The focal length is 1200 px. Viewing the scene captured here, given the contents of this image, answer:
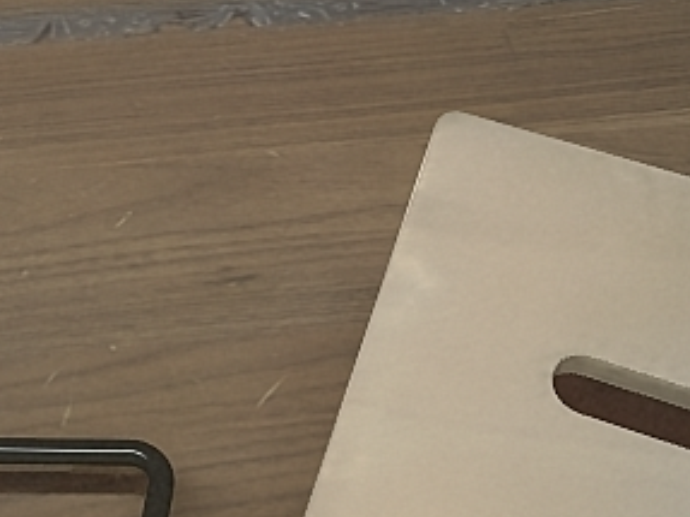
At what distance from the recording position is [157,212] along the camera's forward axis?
0.445 meters

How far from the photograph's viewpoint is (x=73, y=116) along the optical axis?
0.466m

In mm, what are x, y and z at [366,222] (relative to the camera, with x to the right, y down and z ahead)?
(7, -13, 455)

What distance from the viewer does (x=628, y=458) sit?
0.286 meters

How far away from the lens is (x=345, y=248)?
0.447m

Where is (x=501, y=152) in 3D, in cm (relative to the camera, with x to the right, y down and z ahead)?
(4.1, -2.9, 33.4)

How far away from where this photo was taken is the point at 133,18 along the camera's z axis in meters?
0.501

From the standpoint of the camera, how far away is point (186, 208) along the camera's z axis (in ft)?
1.468

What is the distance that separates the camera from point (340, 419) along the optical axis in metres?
0.281

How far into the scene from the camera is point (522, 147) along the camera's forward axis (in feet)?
1.103

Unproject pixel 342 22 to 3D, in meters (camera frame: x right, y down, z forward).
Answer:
(-0.002, -0.100, 0.514)

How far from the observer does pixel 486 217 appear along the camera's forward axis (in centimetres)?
32.1
